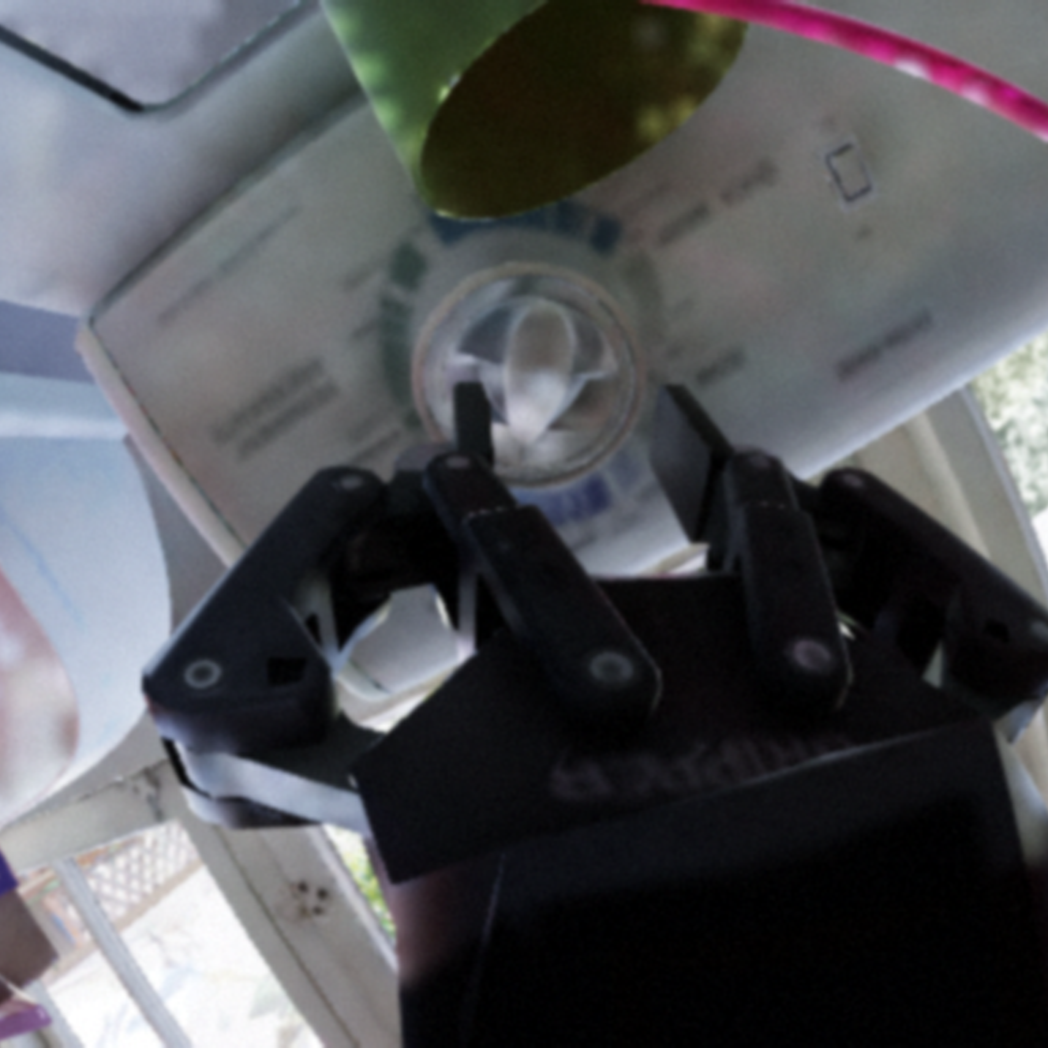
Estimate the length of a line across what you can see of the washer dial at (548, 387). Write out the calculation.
True size: about 6.0 cm
Edge pixels: (445, 320), (616, 431)
Apparent size = sqrt((616 - 445)^2 + (431 - 320)^2) = 204 px
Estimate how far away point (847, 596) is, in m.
0.127
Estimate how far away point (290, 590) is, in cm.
9.7
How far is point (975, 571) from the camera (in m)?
0.095
